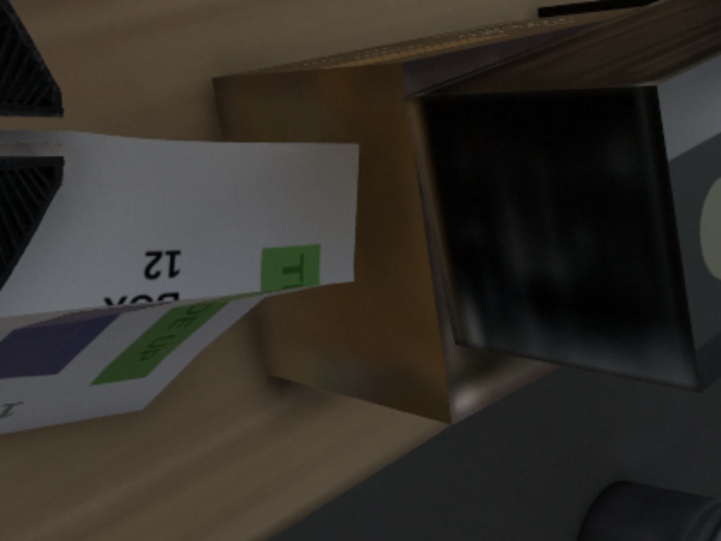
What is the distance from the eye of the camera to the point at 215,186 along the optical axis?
239 millimetres

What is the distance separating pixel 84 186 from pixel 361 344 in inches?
5.10

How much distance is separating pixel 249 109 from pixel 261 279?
10.1cm

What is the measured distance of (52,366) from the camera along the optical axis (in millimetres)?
281

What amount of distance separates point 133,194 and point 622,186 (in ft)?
0.357

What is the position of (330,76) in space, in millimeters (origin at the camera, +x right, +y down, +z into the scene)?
(-9, -56, 301)

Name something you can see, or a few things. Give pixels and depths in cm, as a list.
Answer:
- dark grey box (570,220): 25.2 cm

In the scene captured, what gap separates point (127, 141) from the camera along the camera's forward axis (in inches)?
8.74

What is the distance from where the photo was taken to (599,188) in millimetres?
242

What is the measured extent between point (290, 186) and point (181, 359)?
0.086 metres

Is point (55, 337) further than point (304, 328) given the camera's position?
No

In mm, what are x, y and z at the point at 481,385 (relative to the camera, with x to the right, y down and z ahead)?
(36, 34, 310)

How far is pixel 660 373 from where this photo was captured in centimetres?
25.0

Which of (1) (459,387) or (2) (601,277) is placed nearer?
(2) (601,277)

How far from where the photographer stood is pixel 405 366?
0.312 metres

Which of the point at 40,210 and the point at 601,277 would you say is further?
the point at 601,277

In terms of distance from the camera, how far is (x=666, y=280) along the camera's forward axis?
0.238 m

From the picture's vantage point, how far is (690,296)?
0.776 feet
